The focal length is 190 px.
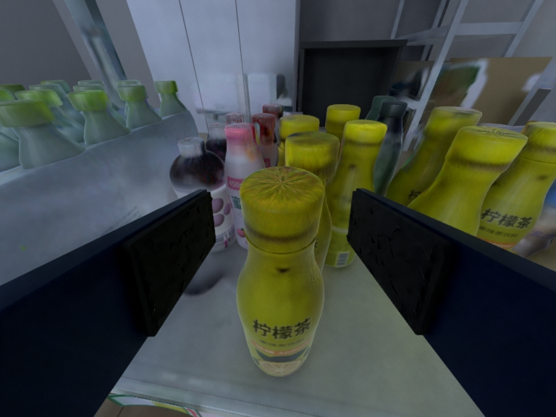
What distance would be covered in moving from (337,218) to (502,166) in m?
0.147

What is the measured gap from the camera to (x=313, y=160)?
14.1 cm

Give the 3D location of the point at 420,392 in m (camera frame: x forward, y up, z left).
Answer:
(0.188, -0.178, -0.139)

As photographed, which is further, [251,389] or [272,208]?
[251,389]

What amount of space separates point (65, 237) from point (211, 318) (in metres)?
0.169

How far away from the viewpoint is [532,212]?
205mm

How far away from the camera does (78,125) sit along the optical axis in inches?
9.04

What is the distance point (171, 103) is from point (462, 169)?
36.9 cm

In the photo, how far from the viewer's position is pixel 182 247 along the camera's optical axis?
60 mm

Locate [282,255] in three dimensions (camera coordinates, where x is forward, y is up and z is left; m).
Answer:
(0.097, -0.023, -0.002)

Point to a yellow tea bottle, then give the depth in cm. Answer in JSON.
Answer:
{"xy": [473, 155], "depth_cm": 15.8}

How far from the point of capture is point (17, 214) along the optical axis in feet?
0.428

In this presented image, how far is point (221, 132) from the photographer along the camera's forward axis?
0.946 ft

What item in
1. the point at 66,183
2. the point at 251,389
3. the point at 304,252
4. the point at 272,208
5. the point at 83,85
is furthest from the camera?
the point at 83,85

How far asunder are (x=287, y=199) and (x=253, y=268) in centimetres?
5.5

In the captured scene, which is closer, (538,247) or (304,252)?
(304,252)

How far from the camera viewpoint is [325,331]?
0.754ft

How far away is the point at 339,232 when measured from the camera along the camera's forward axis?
25.6 centimetres
